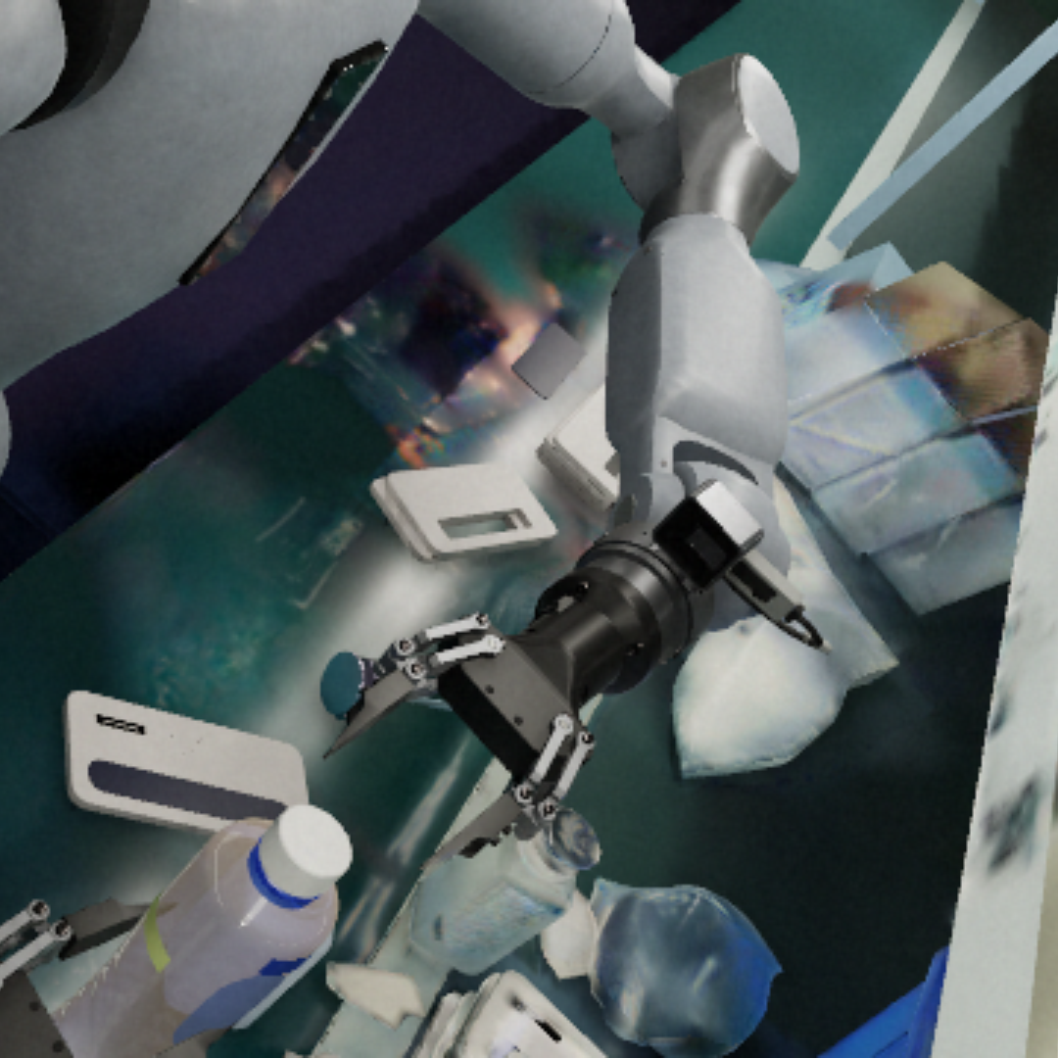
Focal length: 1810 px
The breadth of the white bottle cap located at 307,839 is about 3.6 centimeters.
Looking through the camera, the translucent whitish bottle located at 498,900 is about 105.5 centimeters away.
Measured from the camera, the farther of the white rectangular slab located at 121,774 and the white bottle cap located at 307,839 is the white rectangular slab.
